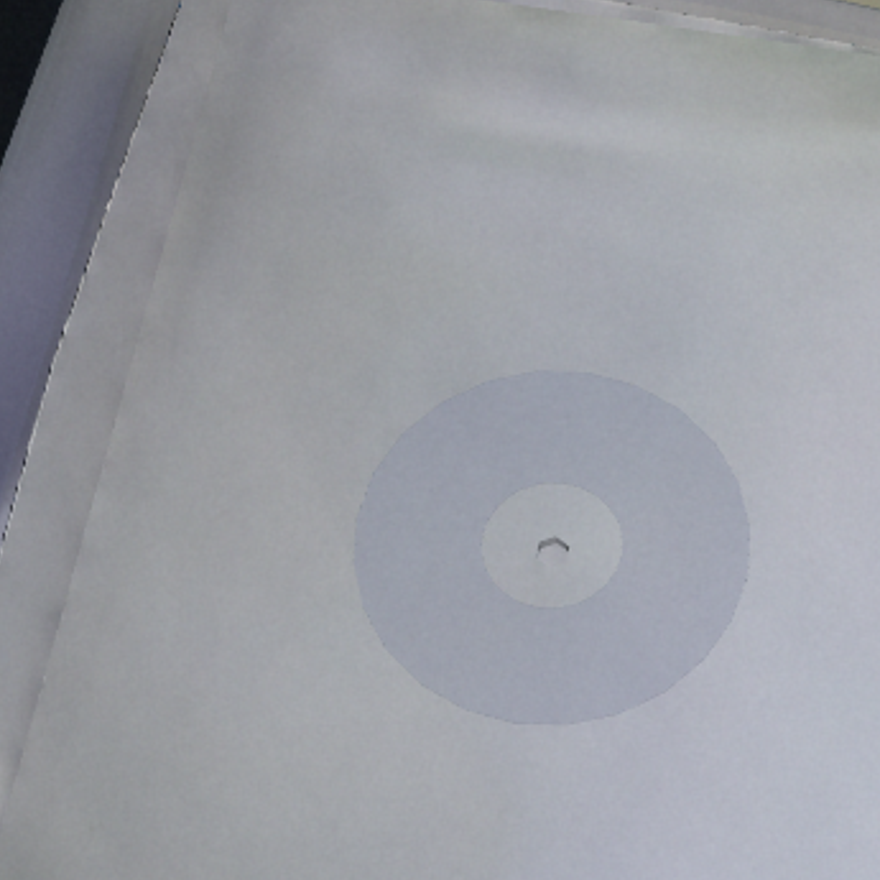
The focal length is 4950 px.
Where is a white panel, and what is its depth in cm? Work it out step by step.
Location: (572, 661)
Edge pixels: (354, 547), (749, 547)
Span in pixels = 749 - 354 = 395 px
True span ≈ 2.7 cm
Depth = focal length · true span / span in pixels = 4950 · 2.7 / 395 = 33.8 cm
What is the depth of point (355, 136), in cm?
35.1
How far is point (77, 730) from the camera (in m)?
0.331
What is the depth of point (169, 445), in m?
0.341
